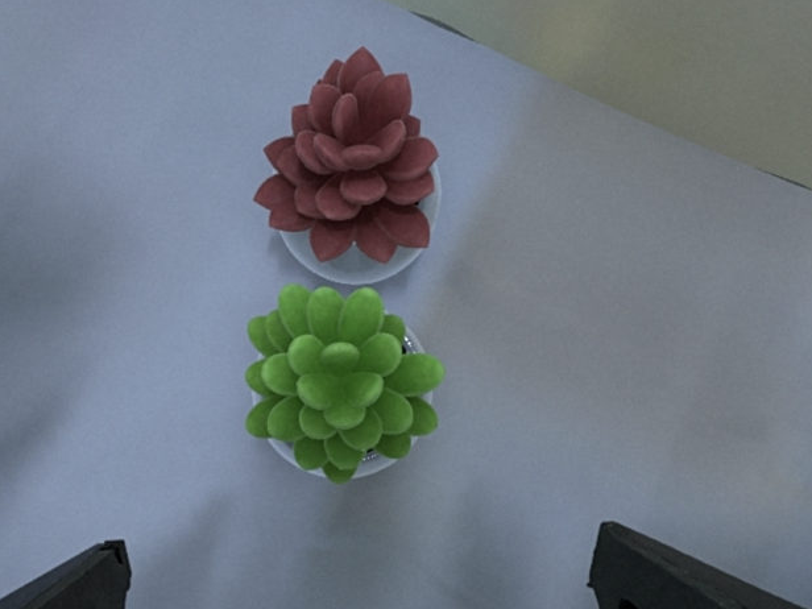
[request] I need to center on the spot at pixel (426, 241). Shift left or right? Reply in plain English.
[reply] Compared with the jaws, the spot at pixel (426, 241) is off to the right.
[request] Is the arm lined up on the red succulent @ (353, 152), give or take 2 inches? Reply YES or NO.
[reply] NO
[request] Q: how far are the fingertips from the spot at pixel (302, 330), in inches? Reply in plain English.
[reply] Measured at the fingertips, my distance to the spot at pixel (302, 330) is 2.9 inches.
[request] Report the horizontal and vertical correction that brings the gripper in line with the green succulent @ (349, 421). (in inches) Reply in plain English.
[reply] Lining the jaws up with the green succulent @ (349, 421) requires a translation of 0.1 inches left and 0.3 inches up.
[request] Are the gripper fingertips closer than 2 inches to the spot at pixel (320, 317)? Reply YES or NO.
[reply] NO
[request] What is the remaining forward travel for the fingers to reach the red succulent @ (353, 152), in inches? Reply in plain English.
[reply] The gripper's remaining advance to be level with the red succulent @ (353, 152) is 3.2 inches.
